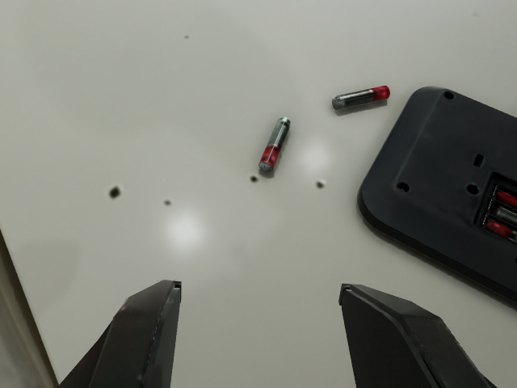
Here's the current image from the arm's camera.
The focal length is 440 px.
[request] What is the current distance between the fingertips and the battery at (266,157) in cm?
[reply] 18.6 cm
[request] how far forward must the claw go to be level with the point at (125,135)
In cm, please.
[reply] 20.4 cm
[request] Is the point at (237,60) less than 49 cm from where the fingers end?
[reply] yep
[request] how far sideways is the point at (125,135) from the tool tip
In cm, please.
[reply] left 8.2 cm
